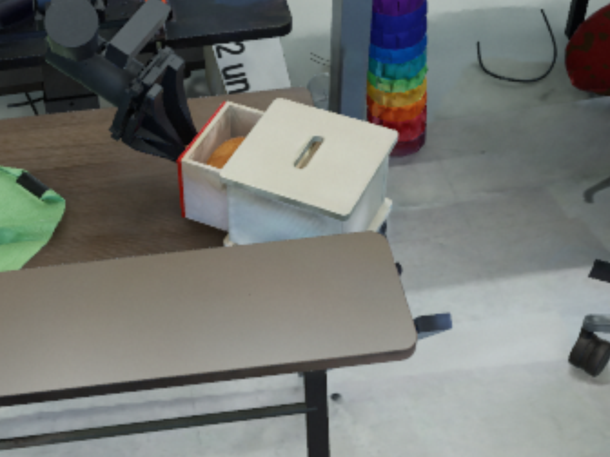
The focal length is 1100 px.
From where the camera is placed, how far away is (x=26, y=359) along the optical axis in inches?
38.23

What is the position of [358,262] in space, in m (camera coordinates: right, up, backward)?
(0.051, -0.032, -1.063)

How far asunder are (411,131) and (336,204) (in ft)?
4.114

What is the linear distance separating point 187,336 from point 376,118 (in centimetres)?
142.8

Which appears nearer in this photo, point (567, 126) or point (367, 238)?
point (367, 238)

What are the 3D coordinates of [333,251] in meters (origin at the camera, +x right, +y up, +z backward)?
(0.027, -0.022, -1.072)

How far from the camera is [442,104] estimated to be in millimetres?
2529

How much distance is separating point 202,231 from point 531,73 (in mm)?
1527

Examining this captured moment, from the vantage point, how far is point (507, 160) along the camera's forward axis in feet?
7.866

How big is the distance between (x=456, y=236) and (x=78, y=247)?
1138 mm

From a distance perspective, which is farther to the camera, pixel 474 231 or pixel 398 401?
pixel 474 231

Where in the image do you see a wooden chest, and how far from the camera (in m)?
[287,187], 1.157 m

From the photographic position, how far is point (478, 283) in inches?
84.65

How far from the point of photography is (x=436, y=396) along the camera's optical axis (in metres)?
1.964

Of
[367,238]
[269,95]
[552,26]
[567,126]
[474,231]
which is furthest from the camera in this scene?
[552,26]

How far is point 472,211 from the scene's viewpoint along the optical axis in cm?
228.9

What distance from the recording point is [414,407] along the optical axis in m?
1.947

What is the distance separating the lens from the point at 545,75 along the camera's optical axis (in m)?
2.593
